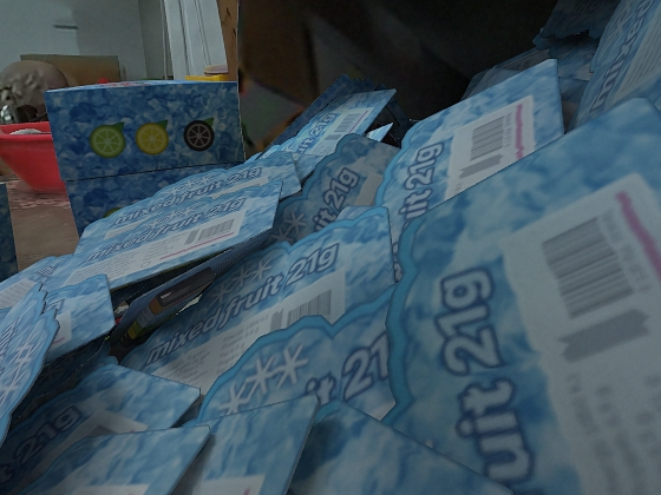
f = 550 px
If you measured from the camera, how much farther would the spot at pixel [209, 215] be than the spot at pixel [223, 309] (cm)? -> approximately 7.9 cm
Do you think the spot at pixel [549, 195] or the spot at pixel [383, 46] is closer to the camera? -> the spot at pixel [549, 195]
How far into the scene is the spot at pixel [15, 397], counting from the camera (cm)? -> approximately 15.4 cm
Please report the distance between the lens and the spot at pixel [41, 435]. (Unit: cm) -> approximately 20.0 cm
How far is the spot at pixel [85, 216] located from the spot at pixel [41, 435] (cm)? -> approximately 42.7 cm
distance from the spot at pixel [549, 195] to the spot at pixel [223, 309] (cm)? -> approximately 14.5 cm
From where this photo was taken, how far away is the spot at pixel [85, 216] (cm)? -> approximately 58.6 cm
